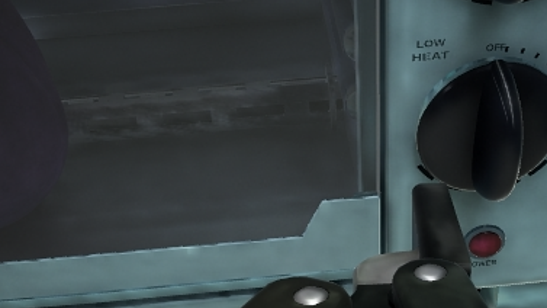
Straight-line distance, the surface at (x=459, y=70) to the surface at (x=512, y=215)?
5.2 cm
Am I right that the surface at (x=512, y=215) is closer to the camera than the surface at (x=505, y=25), or not?
no
how far away is the surface at (x=22, y=286) from the camera in this shot
24.1 cm
does the camera sit more than 10 cm from the surface at (x=459, y=70)
yes
Checking: how far is the surface at (x=504, y=96) from my camera right now?
19.8 cm
What's the distance from my viewpoint to the surface at (x=63, y=273)?
23.9 cm
